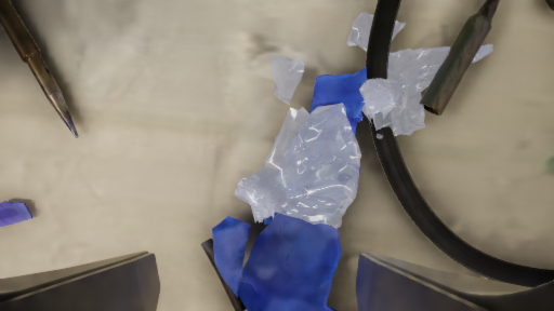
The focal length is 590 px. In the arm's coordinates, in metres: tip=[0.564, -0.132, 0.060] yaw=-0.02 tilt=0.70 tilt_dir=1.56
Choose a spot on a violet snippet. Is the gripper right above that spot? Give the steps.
Violet snippet: at (21, 208)
Where the gripper would land: (260, 258)
Error right in the picture ≈ -0.064 m
Error up in the picture ≈ 0.013 m
Picture right, in the arm's axes = (cos(yaw), sin(yaw)) = (cos(-0.02), sin(-0.02)) = (1.000, -0.020)
Picture up, in the arm's axes = (-sin(yaw), cos(yaw)) = (0.020, 1.000)
Move = error right × picture right + error up × picture up = -0.064 × (1.000, -0.020) + 0.013 × (0.020, 1.000) = (-0.064, 0.014) m
New position = tip + move = (0.564, -0.132) + (-0.064, 0.014) = (0.500, -0.118) m
Length of the move = √((-0.064)² + 0.014²) = 0.066 m
Lined up (within 0.02 m)? 0.066 ≥ 0.02, so no
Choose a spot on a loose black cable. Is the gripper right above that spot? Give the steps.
Loose black cable: at (506, 271)
Where the gripper would land: (260, 258)
Error right in the picture ≈ 0.063 m
Error up in the picture ≈ -0.004 m
Picture right, in the arm's axes = (cos(yaw), sin(yaw)) = (cos(-0.02), sin(-0.02)) = (1.000, -0.020)
Picture up, in the arm's axes = (-sin(yaw), cos(yaw)) = (0.020, 1.000)
Move = error right × picture right + error up × picture up = 0.063 × (1.000, -0.020) + (-0.004) × (0.020, 1.000) = (0.063, -0.005) m
New position = tip + move = (0.564, -0.132) + (0.063, -0.005) = (0.627, -0.137) m
Length of the move = √(0.063² + (-0.005)²) = 0.063 m
Lined up (within 0.02 m)? 0.063 ≥ 0.02, so no
